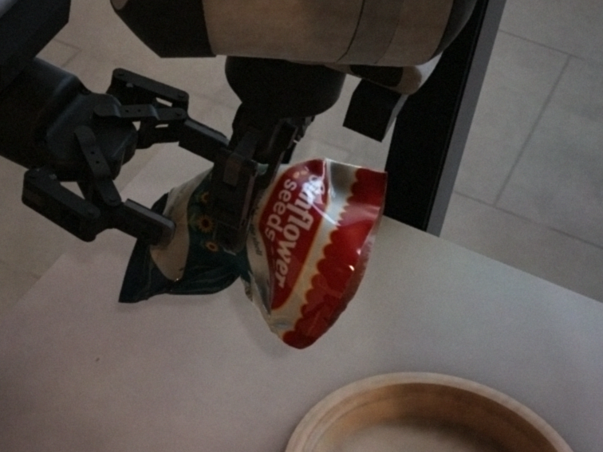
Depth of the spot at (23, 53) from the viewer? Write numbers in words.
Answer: Eight hundred one millimetres.
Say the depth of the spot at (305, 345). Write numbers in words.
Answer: Seven hundred eighty-eight millimetres.
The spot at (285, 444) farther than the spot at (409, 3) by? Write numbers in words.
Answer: Three hundred four millimetres.
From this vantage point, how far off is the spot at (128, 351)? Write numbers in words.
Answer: Nine hundred fifteen millimetres.
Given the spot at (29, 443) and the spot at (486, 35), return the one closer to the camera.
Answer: The spot at (29, 443).
